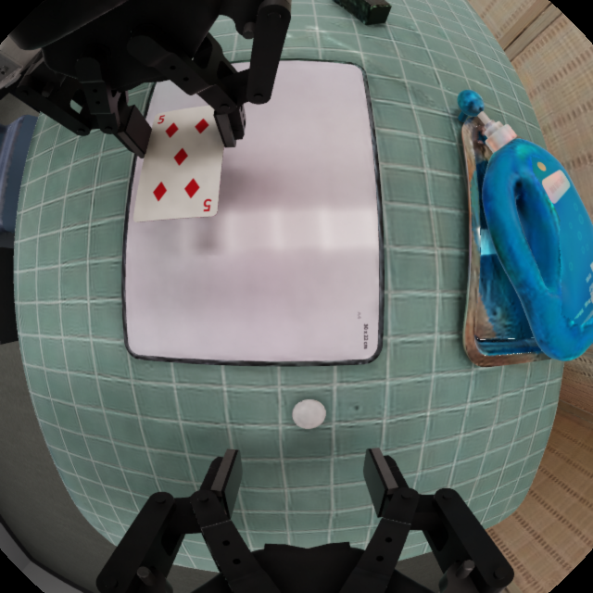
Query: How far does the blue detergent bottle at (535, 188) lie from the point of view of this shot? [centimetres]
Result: about 15.7 centimetres
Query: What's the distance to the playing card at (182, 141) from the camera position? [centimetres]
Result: about 14.4 centimetres
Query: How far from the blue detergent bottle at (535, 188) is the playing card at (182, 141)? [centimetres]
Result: about 28.7 centimetres
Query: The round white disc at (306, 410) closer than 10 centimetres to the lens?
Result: no
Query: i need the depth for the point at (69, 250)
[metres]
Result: about 0.206 metres
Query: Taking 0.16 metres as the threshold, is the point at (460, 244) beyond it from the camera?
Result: yes
